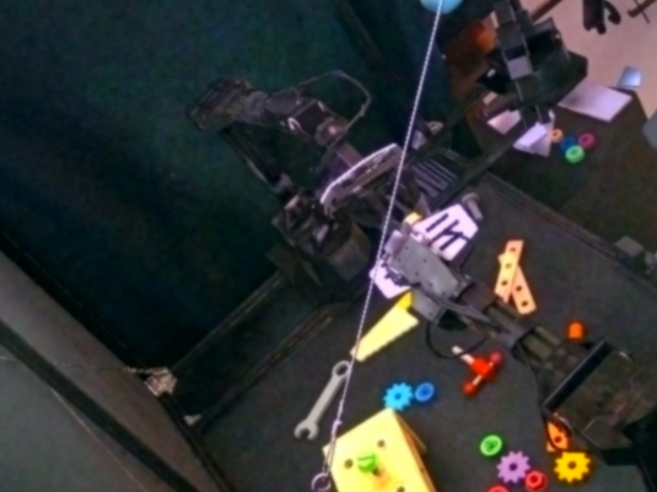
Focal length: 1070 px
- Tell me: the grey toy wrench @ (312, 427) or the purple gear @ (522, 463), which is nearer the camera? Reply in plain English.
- The purple gear is nearer the lens.
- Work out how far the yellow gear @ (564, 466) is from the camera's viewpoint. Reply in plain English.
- It's 158 centimetres away.
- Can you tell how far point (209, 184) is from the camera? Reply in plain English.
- Estimated at 208 centimetres.
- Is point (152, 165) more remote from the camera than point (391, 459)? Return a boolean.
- true
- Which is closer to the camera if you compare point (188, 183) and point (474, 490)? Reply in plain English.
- Point (474, 490) is nearer.
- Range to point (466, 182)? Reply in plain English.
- I'd estimate 208 centimetres.
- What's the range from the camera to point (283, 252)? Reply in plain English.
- I'd say 218 centimetres.
